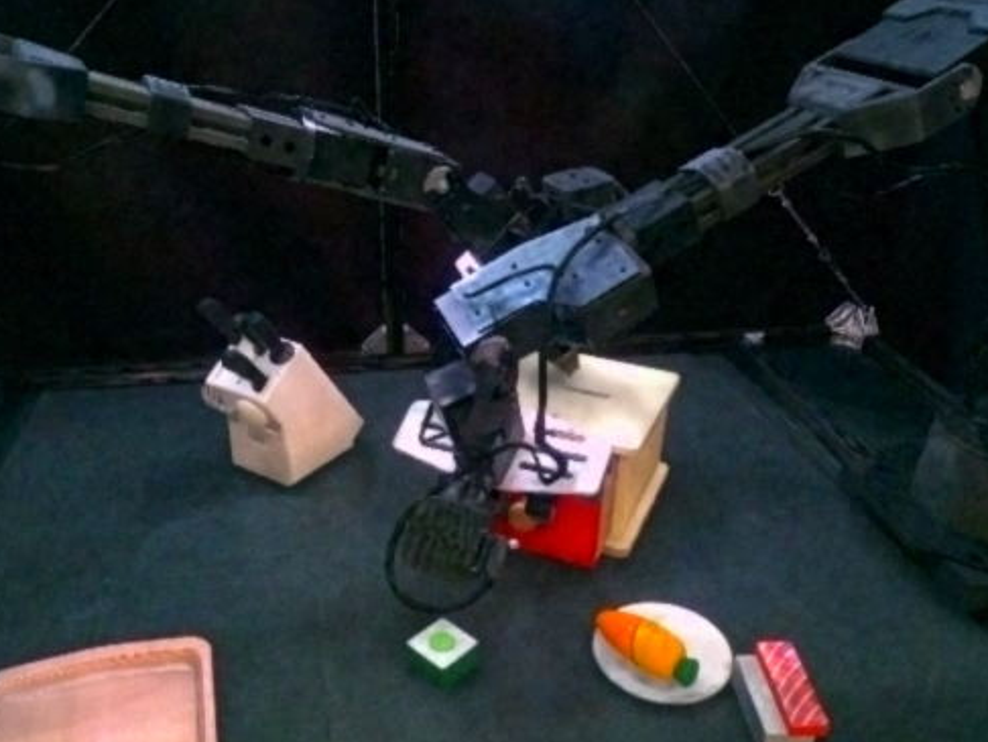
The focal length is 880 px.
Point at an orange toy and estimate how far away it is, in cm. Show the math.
Pixel: (661, 647)
Edge pixels: (634, 639), (699, 671)
Apparent size = sqrt((699 - 634)^2 + (671 - 639)^2) = 72 px
True size: about 4.8 cm
Distance = focal length * true size / apparent size = 880 * 4.8 / 72 = 58.7 cm
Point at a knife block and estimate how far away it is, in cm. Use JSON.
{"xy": [283, 401], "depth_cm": 77.4}
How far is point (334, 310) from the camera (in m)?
1.014
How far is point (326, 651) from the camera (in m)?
0.643
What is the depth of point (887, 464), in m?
0.812
